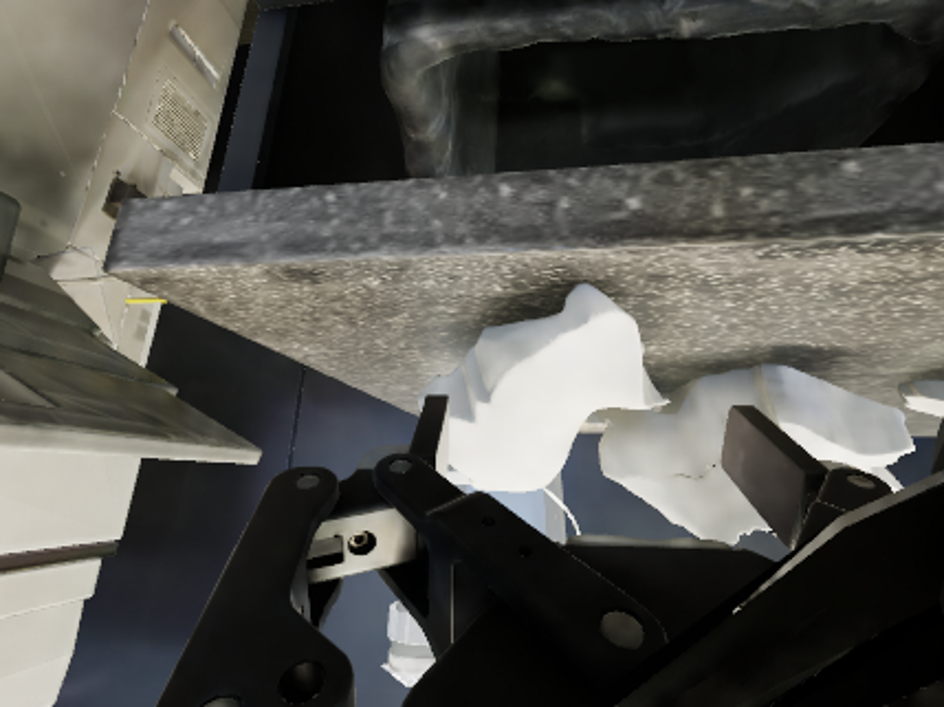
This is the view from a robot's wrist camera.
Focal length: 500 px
**Operator question: how far should I jog the arm left/right and up/down to center on the surface at (764,260), in cm? Use a full sentence.**
In the plane perpendicular to the gripper's axis, the tool must move to align with the surface at (764,260) by 6.8 centimeters to the right and 4.7 centimeters up.

**In this image, how far are the gripper's fingertips from the white crumpled paper at pixel (531,384), in cm? Use a full sentence.**
The white crumpled paper at pixel (531,384) sits 3.7 centimeters from the gripper's fingertips.

**Check whether the surface at (348,366) sits less than 10 centimeters away from the jaw tips. Return a boolean.**
False

**How far is the surface at (764,260) in front of your fingers, counting only the direction they point, in cm? Use a full sentence.**
The fingertips would draw even with the surface at (764,260) after a forward move of 2.5 centimeters.

